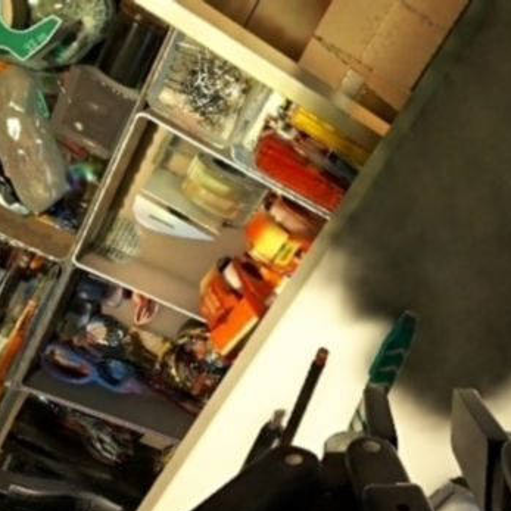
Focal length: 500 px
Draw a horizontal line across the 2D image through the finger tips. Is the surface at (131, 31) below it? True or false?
False.

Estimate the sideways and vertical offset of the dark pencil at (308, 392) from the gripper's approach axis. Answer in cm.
Left by 4.2cm, down by 5.6cm.

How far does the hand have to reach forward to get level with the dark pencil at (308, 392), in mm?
151mm.

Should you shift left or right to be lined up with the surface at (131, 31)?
Left.

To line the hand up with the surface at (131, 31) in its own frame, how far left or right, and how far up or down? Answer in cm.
Left by 17.2cm, up by 18.6cm.

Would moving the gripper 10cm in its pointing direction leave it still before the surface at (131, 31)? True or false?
True.

